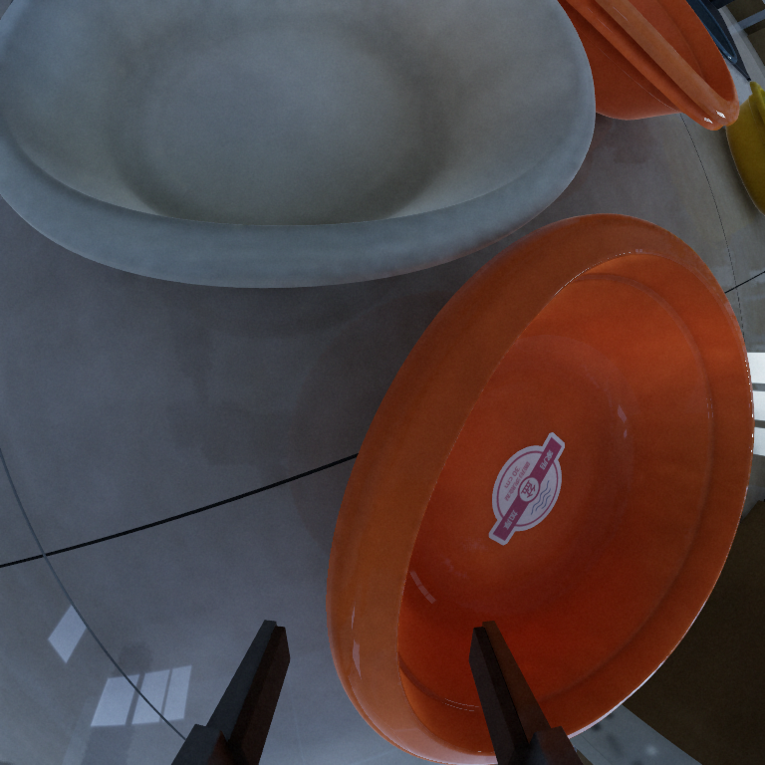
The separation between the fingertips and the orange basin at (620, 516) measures ten inches.
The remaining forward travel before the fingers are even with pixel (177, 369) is four inches.
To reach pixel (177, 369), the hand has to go left.
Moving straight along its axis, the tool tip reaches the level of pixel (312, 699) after four inches.
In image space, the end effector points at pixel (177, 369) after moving up.
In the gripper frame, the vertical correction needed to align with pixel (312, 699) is seven inches down.
